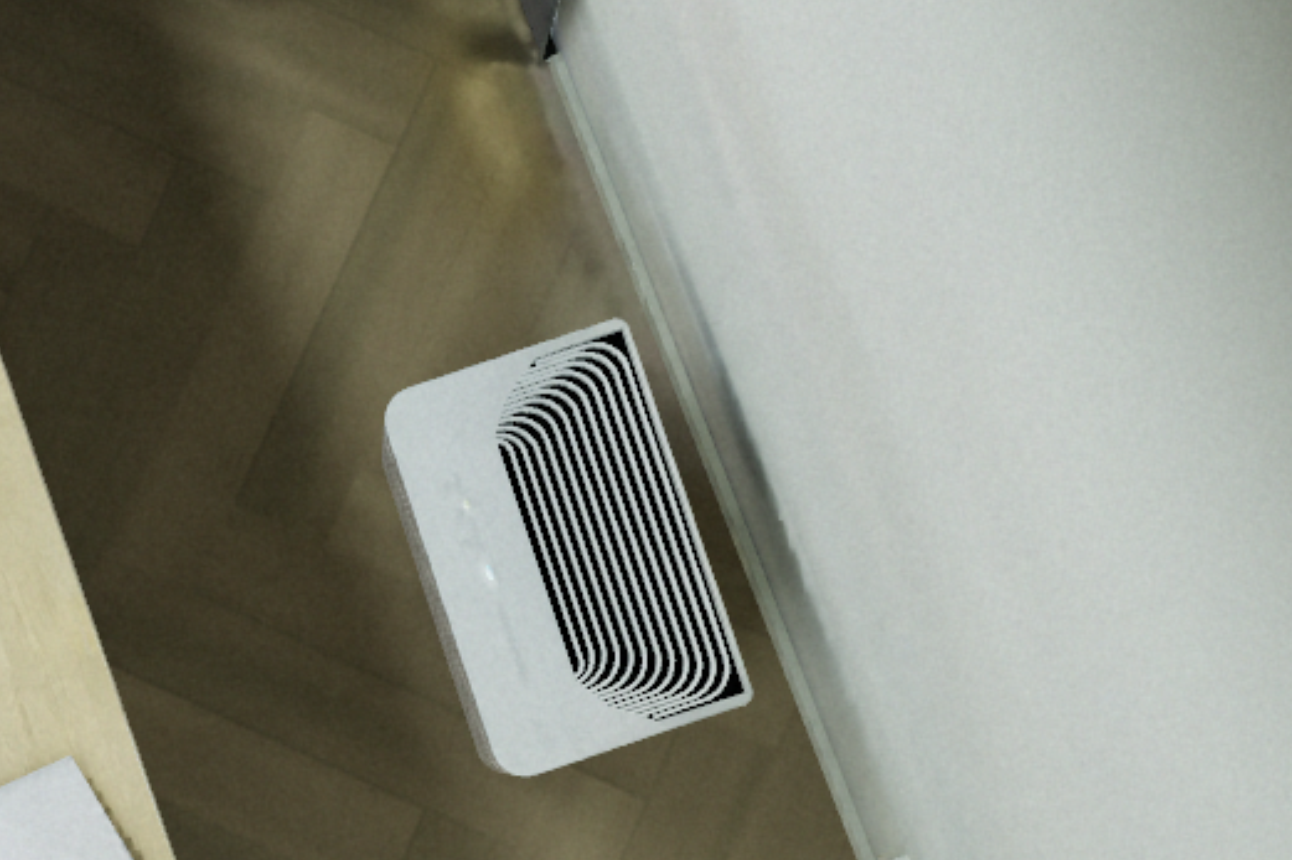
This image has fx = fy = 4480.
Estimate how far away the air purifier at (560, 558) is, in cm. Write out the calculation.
Real size ~ 33.2 cm
Endpoints: (494, 359), (623, 745)
Apparent size = sqrt((623 - 494)**2 + (745 - 359)**2) = 407 px
Depth = focal length * real size / apparent size = 4480 * 33.2 / 407 = 365.4 cm
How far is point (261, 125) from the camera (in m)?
4.25
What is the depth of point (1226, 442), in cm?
198.2
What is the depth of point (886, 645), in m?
3.43
